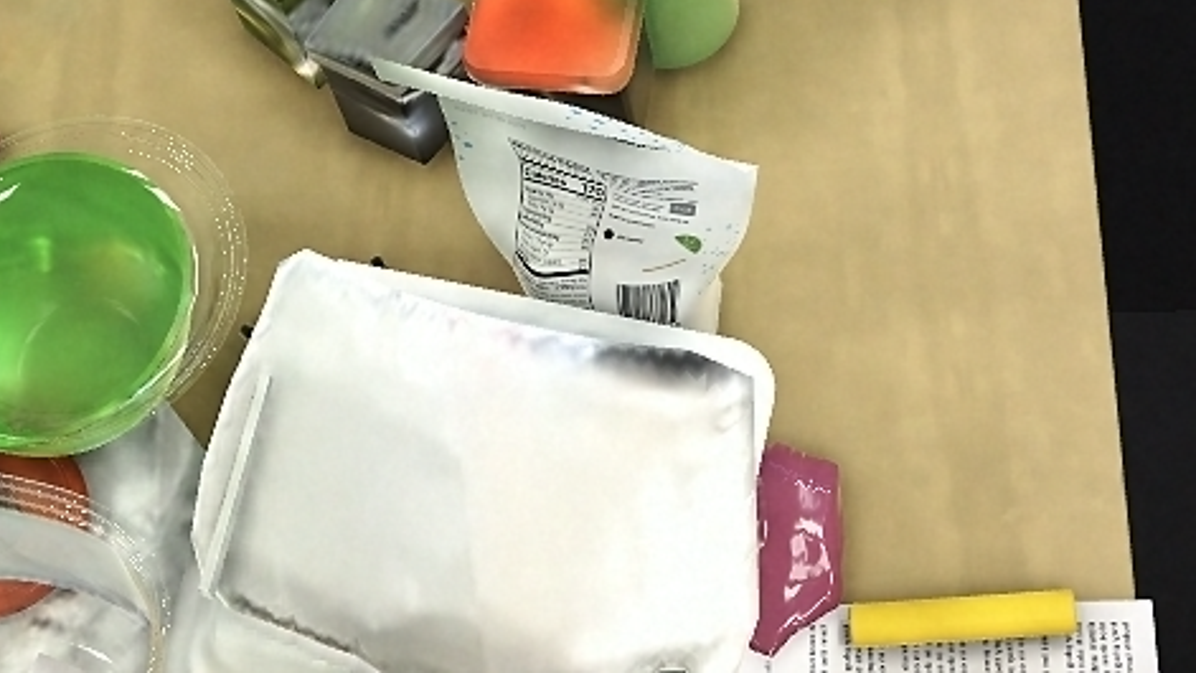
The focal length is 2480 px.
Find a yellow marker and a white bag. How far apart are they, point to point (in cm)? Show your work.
Yellow marker: at (925, 626), depth ≈ 107.8 cm
White bag: at (582, 245), depth ≈ 113.1 cm
Offset across the image ≈ 21.8 cm
Depth offset = 113.1 - 107.8 = 5.3 cm
Total distance = √(offset across the image² + depth offset²) = √(21.8² + 5.3²) = 22.4 cm
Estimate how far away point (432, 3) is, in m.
1.22
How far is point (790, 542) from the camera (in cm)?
111.0
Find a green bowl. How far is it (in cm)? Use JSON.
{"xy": [74, 229], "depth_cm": 119.2}
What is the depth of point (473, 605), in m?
1.02
